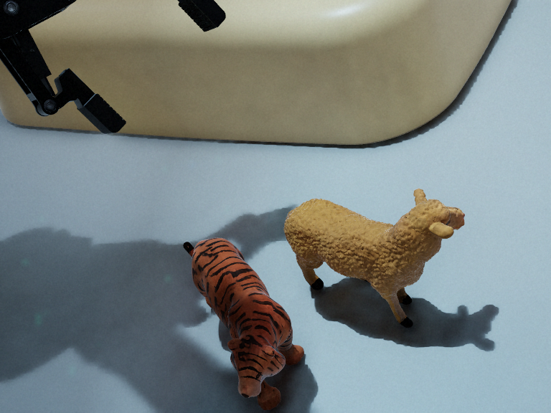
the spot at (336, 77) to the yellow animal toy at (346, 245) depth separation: 0.107m
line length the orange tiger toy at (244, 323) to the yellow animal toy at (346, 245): 0.057m
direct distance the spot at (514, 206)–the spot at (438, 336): 0.087m
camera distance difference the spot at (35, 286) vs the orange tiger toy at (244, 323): 0.148m
